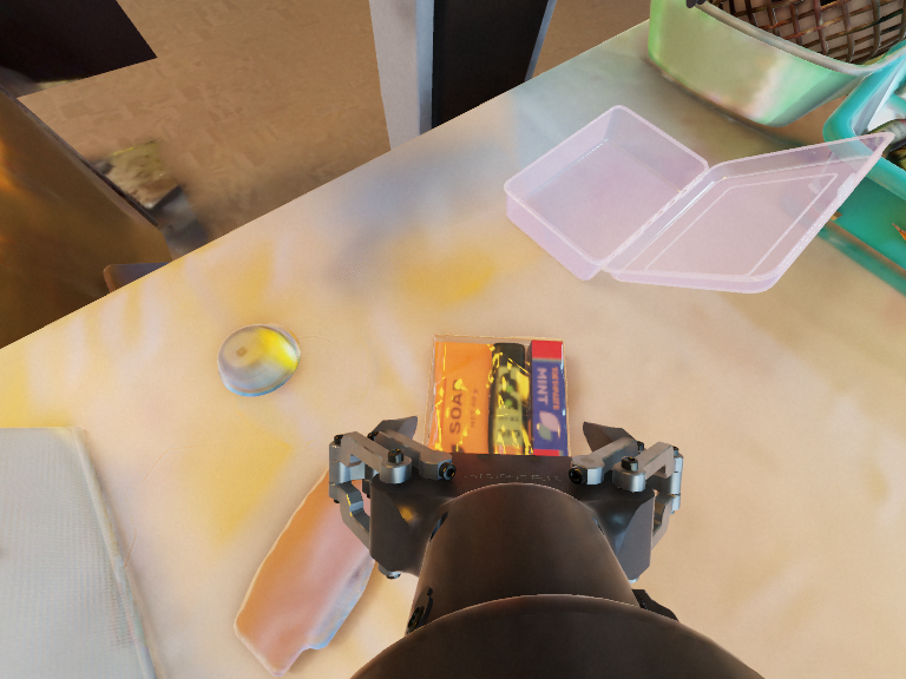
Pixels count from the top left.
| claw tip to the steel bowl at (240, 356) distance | 18.0cm |
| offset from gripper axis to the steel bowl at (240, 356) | 17.5cm left / 4.0cm up |
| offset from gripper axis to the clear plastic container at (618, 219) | 11.5cm right / 15.7cm up |
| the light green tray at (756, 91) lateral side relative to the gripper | Right |
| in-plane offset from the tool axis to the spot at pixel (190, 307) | 23.8cm left / 7.4cm up |
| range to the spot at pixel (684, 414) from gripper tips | 14.2cm |
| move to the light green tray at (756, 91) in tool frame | 26.7cm right / 29.6cm up / 14.4cm forward |
